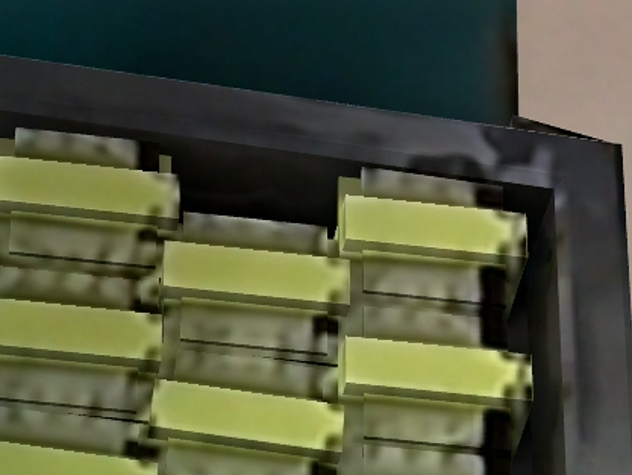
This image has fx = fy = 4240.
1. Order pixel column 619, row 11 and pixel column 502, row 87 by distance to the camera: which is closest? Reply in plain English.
pixel column 502, row 87
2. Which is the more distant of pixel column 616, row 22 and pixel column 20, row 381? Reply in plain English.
Pixel column 616, row 22, I'd say.
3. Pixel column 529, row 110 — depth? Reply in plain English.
Approximately 144.8 cm.
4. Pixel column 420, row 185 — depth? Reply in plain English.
41.0 cm, roughly.
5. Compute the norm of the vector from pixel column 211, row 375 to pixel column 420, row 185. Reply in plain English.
Just about 3.2 cm.
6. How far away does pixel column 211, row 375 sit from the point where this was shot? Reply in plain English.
Estimated at 39.1 cm.
